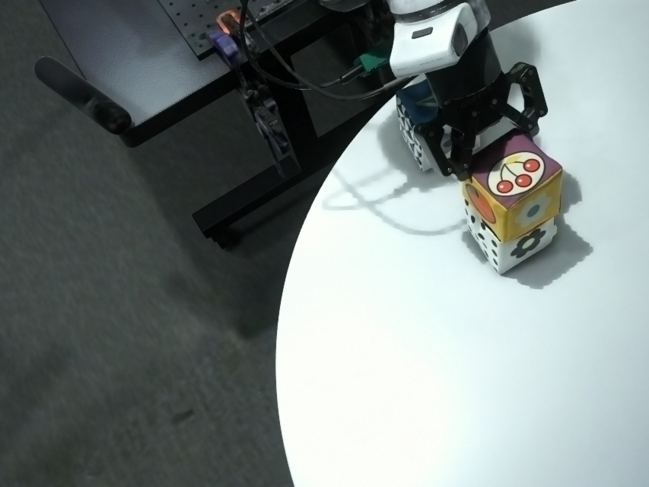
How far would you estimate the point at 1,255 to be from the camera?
2061mm

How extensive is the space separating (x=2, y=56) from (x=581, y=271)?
1.96 meters

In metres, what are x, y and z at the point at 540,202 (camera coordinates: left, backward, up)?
(-0.231, -0.885, 0.044)

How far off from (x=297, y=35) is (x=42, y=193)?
1.18 m

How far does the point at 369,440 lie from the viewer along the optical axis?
36.46 inches

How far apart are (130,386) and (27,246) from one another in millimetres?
493

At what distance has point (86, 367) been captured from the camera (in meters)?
1.87

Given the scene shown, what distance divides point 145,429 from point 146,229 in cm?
49.4

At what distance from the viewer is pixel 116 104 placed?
44.11 inches

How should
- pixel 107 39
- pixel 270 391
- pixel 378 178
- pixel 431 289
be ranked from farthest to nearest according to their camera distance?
pixel 270 391
pixel 107 39
pixel 378 178
pixel 431 289

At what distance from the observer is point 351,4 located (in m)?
0.82

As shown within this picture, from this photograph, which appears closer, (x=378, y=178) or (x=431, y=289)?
(x=431, y=289)

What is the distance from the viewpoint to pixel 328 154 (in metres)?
1.87

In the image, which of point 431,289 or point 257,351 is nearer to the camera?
point 431,289

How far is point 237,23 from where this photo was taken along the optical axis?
1.14 m

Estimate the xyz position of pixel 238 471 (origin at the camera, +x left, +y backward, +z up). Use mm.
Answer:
(174, -1691, -463)

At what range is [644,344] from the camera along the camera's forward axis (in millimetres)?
917
